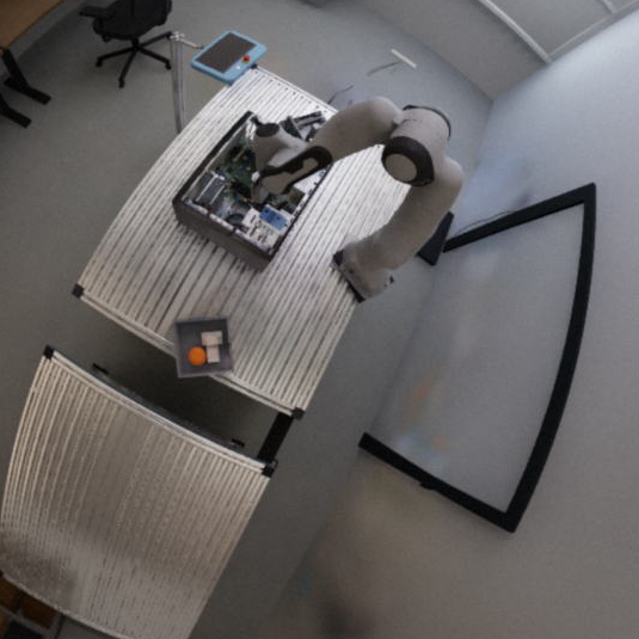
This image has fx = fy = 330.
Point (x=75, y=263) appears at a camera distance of 1.58 metres.
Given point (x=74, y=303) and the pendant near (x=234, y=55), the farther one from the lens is point (x=74, y=303).
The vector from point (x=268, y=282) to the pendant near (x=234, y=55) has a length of 1.03 metres.
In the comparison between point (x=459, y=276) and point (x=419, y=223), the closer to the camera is point (x=419, y=223).
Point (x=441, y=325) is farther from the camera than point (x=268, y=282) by 0.81 metres.
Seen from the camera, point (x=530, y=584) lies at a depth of 0.67 metres.
